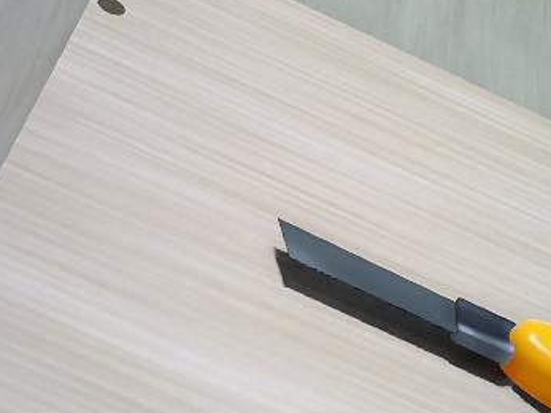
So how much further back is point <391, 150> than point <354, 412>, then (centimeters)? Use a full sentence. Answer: The difference in camera distance, point <391, 150> minus point <354, 412>, is 11.3 centimetres.
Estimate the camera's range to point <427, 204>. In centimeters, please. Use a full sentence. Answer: Measured from the camera, point <427, 204> is 64.5 centimetres away.
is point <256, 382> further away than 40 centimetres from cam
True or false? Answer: true
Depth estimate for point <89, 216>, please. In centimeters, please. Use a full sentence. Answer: The scene depth at point <89, 216> is 56.8 centimetres.
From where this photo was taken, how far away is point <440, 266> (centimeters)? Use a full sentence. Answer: Measured from the camera, point <440, 266> is 62.0 centimetres away.
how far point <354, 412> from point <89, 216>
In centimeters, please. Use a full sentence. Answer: The direct distance between point <354, 412> and point <89, 216> works out to 9.3 centimetres.
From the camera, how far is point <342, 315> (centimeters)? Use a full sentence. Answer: Point <342, 315> has a depth from the camera of 58.0 centimetres.
